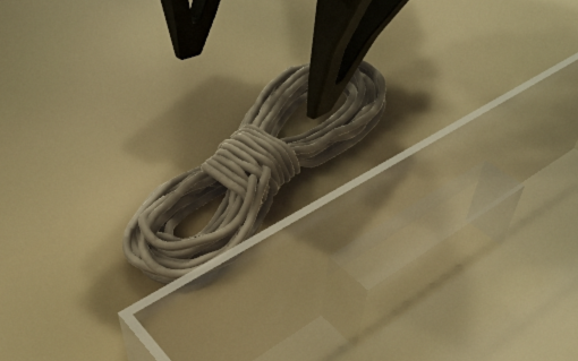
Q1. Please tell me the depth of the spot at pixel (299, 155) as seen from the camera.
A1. ~11.8 inches

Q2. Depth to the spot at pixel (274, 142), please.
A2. ~11.5 inches

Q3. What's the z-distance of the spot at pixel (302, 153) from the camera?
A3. ~11.7 inches

